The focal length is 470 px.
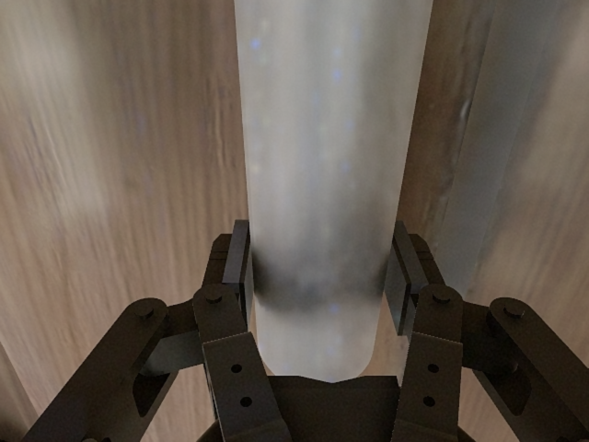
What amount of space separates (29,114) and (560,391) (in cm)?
21.5

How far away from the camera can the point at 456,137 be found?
164 mm

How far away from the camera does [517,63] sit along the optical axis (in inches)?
5.77

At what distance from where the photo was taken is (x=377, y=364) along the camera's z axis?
0.790 feet

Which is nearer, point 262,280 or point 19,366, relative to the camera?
point 262,280

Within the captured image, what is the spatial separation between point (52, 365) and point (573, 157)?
1.058 ft

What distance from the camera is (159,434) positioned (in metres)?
0.335

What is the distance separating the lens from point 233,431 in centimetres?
9.2

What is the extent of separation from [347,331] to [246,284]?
0.124ft

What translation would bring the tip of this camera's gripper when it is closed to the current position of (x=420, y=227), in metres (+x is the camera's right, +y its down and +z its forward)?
(0.042, -0.007, 0.017)

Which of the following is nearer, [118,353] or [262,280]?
[118,353]

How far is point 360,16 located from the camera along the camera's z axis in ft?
0.304

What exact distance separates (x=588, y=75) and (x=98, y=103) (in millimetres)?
176

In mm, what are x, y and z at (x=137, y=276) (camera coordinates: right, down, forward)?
(-82, 29, 244)

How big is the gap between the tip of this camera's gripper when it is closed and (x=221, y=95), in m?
0.067

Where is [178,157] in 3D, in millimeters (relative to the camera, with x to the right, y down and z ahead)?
(-49, -26, 195)

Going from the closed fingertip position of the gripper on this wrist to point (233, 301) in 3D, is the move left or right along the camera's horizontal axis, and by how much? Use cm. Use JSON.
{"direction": "left", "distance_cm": 2.6}

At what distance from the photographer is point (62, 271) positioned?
0.255 m

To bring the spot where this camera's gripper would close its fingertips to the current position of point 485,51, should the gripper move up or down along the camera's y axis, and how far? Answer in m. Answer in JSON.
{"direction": "up", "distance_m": 0.063}

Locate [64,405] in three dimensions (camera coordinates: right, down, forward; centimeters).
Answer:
(-5.0, 4.1, 10.2)

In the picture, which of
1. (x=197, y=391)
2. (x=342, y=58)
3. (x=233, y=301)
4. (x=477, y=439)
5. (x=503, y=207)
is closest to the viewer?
(x=342, y=58)

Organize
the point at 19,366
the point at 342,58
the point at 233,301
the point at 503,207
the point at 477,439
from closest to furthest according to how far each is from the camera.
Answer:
the point at 342,58 < the point at 233,301 < the point at 503,207 < the point at 477,439 < the point at 19,366

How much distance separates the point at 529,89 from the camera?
0.150 meters

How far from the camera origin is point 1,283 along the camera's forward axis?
273mm

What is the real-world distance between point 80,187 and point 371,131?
0.159 meters

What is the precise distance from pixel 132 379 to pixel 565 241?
160mm

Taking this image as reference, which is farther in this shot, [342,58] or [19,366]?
[19,366]
